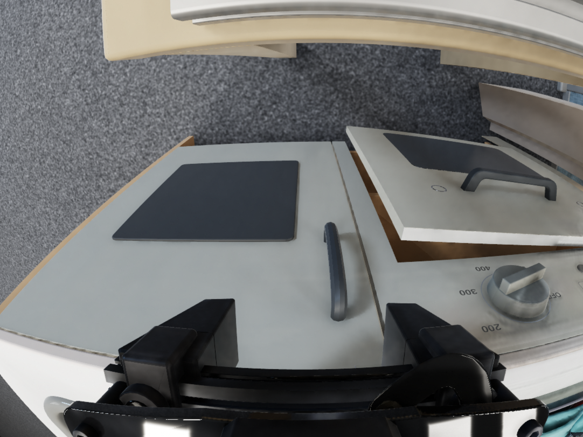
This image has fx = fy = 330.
Which direction, left or right, aligns the end effector with the stove knob located at [522, 294]? Format: JSON
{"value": "right"}
Is the point at [184, 173] found on the right side of the jaws from the camera's view? Format: JSON
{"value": false}
The oven door located at [424, 202], relative to the gripper: left side or right side? Format: JSON
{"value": "right"}
How far ahead, along the approach direction, is the oven door located at [424, 202] from the gripper fingers, in mm? Format: JSON
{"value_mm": 141}
Check: the point at [74, 247] lies to the left of the end effector? Format: JSON
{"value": true}
How far forward of the tool tip is the stove knob located at [522, 294], along the tool axis, in mm? Format: JSON
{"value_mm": 56}
